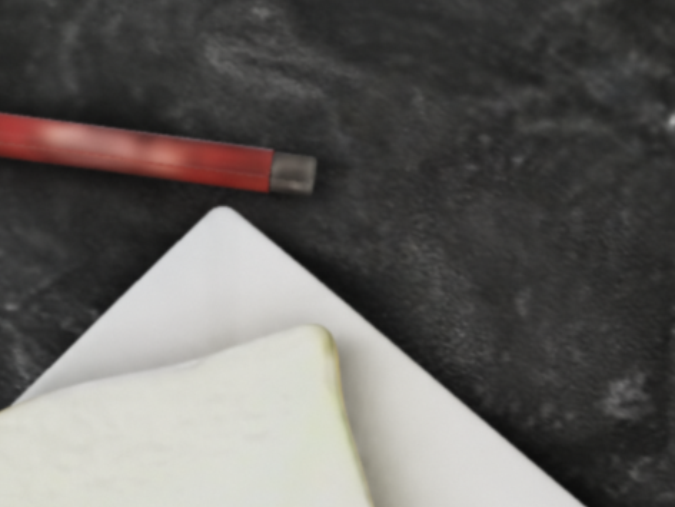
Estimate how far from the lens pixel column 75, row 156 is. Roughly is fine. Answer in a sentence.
Along the camera's viewing axis, pixel column 75, row 156 is 100 centimetres out.
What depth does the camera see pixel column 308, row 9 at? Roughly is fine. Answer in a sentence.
The camera depth at pixel column 308, row 9 is 103 centimetres.
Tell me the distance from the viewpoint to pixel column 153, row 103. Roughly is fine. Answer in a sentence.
From where the picture was taken, pixel column 153, row 103 is about 102 centimetres away.
